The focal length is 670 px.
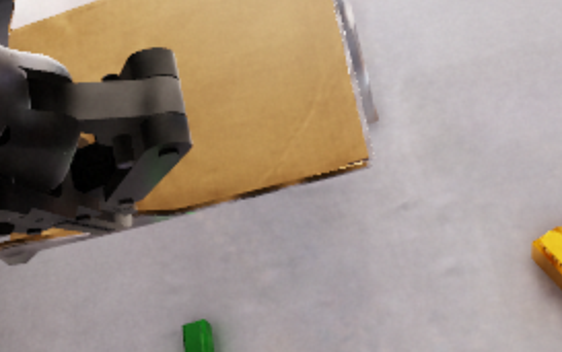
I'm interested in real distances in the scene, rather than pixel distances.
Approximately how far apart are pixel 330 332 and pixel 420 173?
0.118 m

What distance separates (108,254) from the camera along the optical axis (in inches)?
18.79

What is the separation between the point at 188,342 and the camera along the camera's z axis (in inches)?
15.94

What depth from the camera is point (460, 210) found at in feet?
1.368

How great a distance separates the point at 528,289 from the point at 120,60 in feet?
0.826

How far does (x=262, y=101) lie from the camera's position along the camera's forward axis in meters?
0.308

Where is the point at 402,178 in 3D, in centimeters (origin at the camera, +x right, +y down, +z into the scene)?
(7.7, 0.1, 44.1)

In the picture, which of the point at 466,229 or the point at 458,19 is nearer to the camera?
the point at 466,229

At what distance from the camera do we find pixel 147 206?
1.000 ft

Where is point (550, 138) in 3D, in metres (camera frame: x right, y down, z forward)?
(0.163, -0.022, 0.426)

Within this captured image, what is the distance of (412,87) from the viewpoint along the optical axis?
478 mm

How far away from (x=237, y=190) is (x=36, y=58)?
0.163 metres

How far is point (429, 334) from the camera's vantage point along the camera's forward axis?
382 mm

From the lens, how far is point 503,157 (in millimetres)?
428

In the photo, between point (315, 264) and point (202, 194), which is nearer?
point (202, 194)

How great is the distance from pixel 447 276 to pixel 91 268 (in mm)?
246
